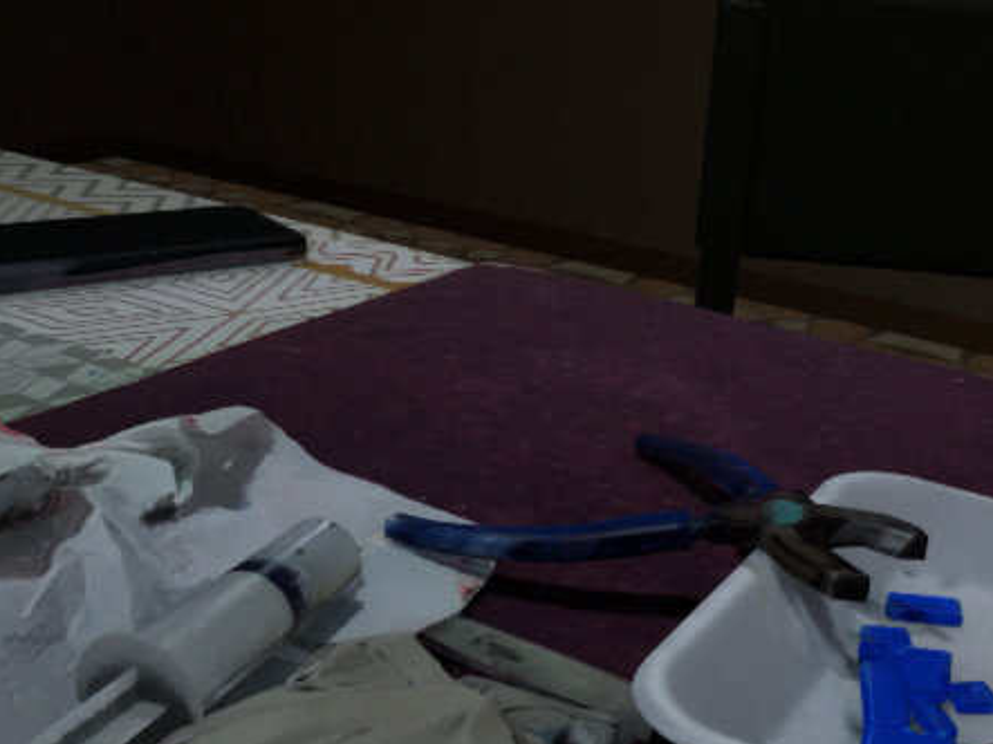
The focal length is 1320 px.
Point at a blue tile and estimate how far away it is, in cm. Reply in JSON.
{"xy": [924, 612], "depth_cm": 35.1}
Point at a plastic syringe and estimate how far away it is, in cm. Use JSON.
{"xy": [218, 644], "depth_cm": 27.7}
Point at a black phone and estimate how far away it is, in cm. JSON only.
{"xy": [106, 243], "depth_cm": 58.7}
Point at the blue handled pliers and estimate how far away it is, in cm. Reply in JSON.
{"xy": [817, 527], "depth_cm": 34.1}
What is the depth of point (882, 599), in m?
0.361
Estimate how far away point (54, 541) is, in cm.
32.1
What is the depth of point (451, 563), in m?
0.359
